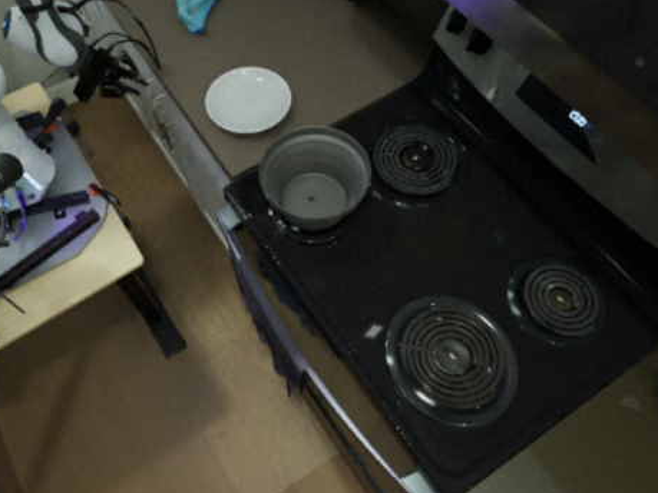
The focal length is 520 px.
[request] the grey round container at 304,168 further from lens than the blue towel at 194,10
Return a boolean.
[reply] false
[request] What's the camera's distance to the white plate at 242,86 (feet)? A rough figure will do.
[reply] 4 feet from the camera.
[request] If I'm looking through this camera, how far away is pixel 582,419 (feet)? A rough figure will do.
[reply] Pixel 582,419 sits about 3 feet away.
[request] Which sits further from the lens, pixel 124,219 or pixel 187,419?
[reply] pixel 187,419
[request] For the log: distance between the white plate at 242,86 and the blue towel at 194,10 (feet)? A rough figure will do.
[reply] My estimate is 1 foot.
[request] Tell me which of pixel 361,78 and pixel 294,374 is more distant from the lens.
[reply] Looks like pixel 361,78.
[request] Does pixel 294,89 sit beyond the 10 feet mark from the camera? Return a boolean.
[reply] false
